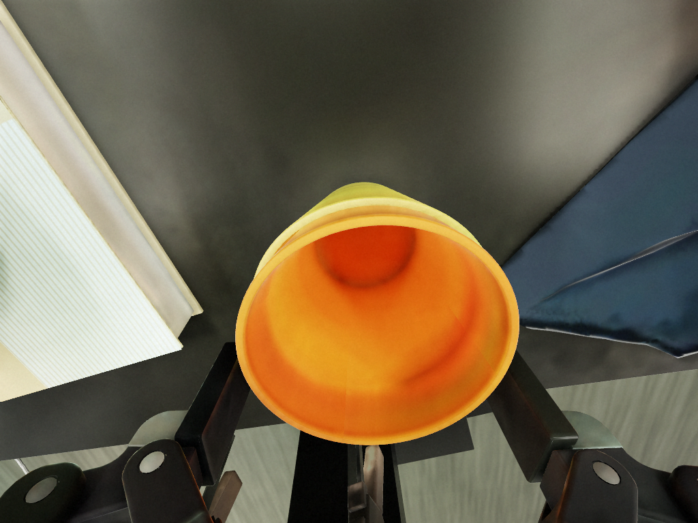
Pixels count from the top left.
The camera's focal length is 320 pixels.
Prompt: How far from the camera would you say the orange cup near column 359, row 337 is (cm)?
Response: Looks like 14.1cm.

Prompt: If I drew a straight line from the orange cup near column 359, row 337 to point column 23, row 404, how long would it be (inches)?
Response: Estimated: 11.0in.

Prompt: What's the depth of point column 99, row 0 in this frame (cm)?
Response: 13.6cm from the camera.

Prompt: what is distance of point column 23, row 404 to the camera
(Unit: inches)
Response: Approximately 9.5in.

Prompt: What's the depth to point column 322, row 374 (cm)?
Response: Looks like 11.9cm.

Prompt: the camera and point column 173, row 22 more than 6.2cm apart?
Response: Yes

